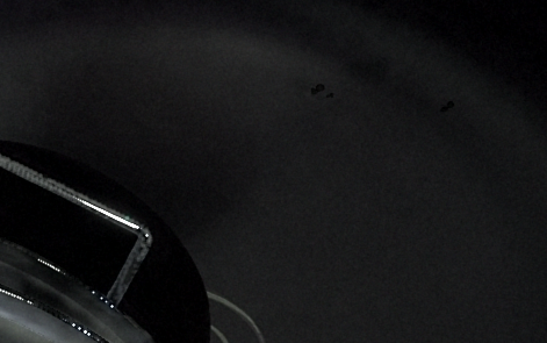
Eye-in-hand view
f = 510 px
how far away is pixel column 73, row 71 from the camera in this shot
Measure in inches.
5.1 inches
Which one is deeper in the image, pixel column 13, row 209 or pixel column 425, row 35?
pixel column 425, row 35
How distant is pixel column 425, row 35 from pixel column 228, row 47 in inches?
1.7 inches
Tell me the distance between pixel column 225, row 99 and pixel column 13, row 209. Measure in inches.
2.5 inches
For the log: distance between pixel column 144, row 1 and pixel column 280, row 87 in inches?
1.5 inches
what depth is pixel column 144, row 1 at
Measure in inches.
4.7 inches
